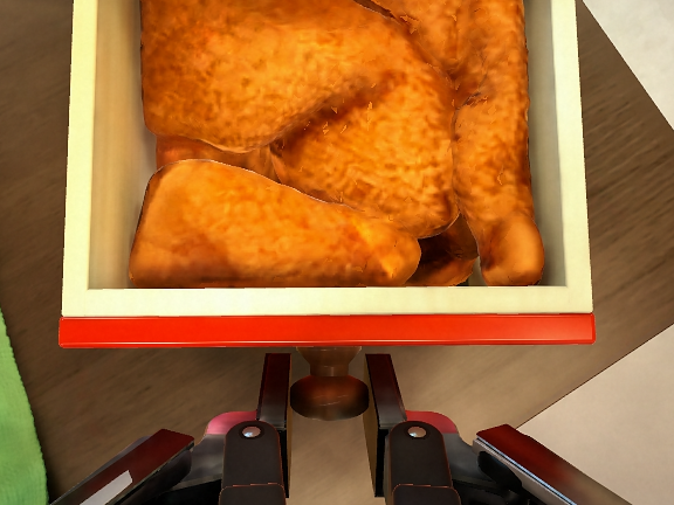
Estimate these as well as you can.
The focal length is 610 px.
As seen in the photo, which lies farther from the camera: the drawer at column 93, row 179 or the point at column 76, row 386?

the point at column 76, row 386

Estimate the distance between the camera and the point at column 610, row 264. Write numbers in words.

two hundred thirty-four millimetres

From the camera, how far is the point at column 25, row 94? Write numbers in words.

two hundred thirty millimetres

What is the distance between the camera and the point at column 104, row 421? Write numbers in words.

two hundred twenty-three millimetres

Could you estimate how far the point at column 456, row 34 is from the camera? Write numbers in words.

one hundred fifty-eight millimetres

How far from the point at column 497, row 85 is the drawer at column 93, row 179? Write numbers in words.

ninety-nine millimetres

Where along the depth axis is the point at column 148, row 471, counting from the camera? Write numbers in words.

one hundred seventeen millimetres

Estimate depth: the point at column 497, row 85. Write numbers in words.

one hundred fifty-two millimetres

